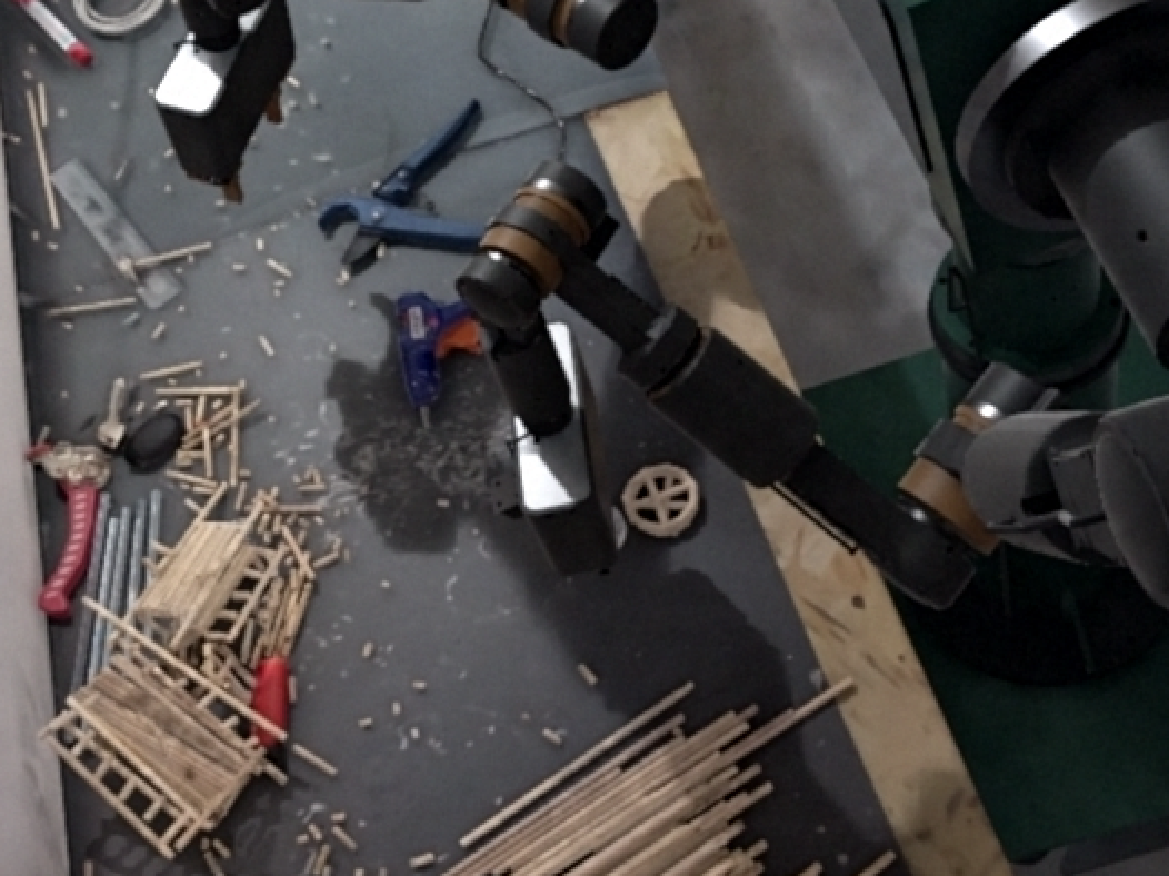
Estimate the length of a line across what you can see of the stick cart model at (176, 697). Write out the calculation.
True span ≈ 13.8 cm
Edge pixels: (94, 786), (226, 645)
Span in pixels = √((226 − 94)² + (786 − 645)²) = 193 px
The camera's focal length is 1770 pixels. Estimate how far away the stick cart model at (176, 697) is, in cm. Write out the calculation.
Depth = focal length × true span / span in pixels = 1770 × 13.8 / 193 = 126.6 cm
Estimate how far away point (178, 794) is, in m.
1.25
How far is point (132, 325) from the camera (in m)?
1.56
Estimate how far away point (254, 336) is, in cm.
151.6
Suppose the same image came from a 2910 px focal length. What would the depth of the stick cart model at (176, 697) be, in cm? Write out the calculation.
Depth = focal length × true span / span in pixels = 2910 × 13.8 / 193 = 208.1 cm
